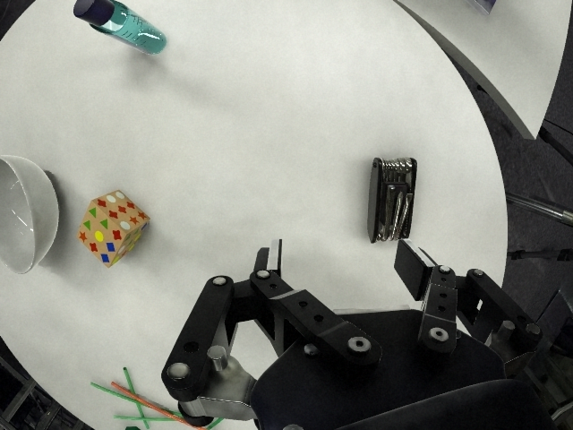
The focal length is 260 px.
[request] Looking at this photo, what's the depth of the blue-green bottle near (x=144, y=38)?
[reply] The camera is 17.9 cm from the blue-green bottle near (x=144, y=38).
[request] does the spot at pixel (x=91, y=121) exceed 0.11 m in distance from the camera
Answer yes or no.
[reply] yes
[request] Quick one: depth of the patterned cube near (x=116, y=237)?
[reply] It's about 22.4 cm away.
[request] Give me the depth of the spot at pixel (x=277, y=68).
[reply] Roughly 23.0 cm.
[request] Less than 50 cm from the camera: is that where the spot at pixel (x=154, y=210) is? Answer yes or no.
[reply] yes
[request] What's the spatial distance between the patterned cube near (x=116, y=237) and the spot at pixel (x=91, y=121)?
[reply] Looks like 14.8 cm.
